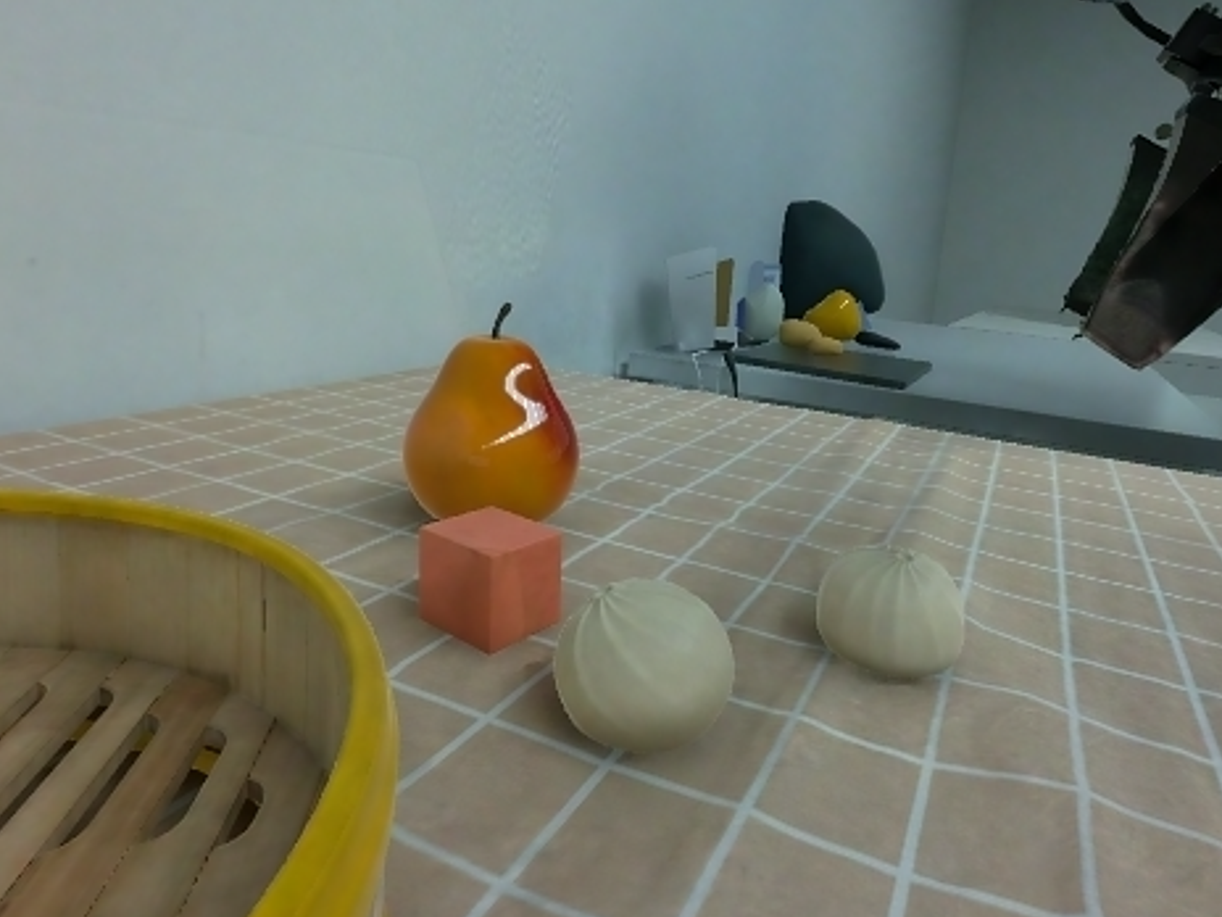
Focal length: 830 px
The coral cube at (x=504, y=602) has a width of 0.049 m.
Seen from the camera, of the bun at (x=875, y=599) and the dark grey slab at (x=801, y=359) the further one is the dark grey slab.
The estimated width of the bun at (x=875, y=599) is 0.049 m.
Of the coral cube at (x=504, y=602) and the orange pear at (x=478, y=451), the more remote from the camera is the orange pear.
